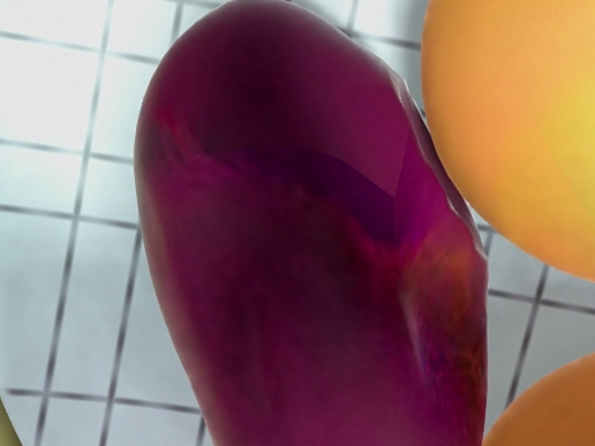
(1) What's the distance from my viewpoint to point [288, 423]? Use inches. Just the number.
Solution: 5.5
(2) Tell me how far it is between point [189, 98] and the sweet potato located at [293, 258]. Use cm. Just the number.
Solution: 2.8
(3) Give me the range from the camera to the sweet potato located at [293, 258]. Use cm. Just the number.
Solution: 13.5
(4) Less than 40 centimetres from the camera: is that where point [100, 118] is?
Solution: Yes.
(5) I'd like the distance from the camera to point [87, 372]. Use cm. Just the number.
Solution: 19.6
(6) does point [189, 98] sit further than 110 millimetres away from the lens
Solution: Yes.
